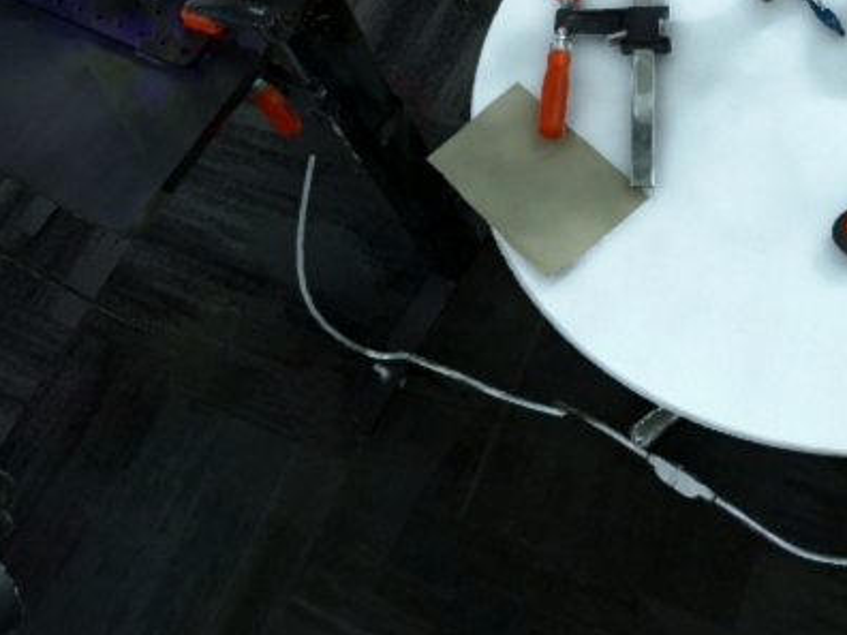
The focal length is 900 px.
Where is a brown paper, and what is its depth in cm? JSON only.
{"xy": [550, 210], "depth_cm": 73.7}
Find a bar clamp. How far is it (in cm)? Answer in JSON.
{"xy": [647, 35], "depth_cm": 77.8}
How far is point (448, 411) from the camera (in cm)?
142.3
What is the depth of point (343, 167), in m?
1.664
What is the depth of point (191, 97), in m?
0.742
